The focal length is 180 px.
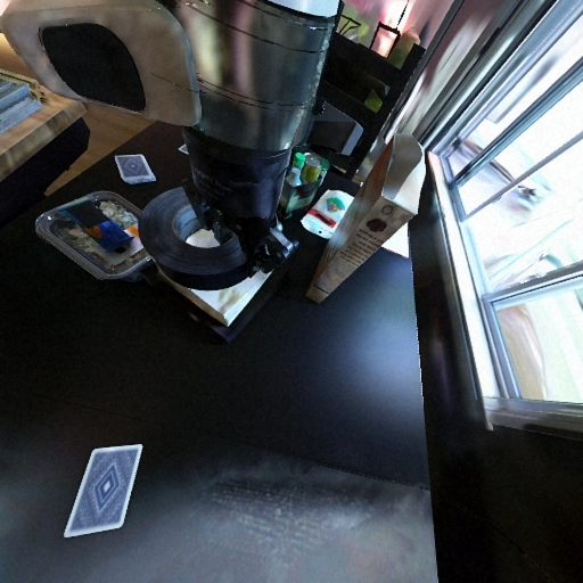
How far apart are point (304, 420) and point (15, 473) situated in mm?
407

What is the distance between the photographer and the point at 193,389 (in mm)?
323

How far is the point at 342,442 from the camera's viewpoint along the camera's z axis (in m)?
0.346

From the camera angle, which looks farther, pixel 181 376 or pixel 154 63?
pixel 181 376

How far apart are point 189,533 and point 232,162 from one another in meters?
0.459

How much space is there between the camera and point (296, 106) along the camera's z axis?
9.2 cm

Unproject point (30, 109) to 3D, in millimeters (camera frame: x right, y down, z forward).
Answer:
(-610, -424, 420)

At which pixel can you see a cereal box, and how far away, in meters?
[392,194], 0.207 meters

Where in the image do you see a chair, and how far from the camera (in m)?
(326, 91), 0.828 m

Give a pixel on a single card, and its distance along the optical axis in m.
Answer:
(108, 506), 0.247 m

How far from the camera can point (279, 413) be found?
0.340m

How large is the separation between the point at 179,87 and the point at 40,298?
0.481 meters

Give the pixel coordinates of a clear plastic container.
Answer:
[91,251]

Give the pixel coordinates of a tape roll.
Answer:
[230, 262]

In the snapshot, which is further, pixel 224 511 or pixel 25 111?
pixel 25 111

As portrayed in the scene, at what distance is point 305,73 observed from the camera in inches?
3.28

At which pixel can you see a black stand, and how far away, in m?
[255, 304], 0.380 m

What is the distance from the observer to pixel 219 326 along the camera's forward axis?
0.340 metres

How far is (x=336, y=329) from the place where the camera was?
17.32 inches

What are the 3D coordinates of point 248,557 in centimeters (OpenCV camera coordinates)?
(-6.2, 38.3, 25.9)

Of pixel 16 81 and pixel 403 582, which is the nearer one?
pixel 403 582

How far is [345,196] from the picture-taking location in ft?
1.979

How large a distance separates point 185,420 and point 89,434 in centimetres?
12.9
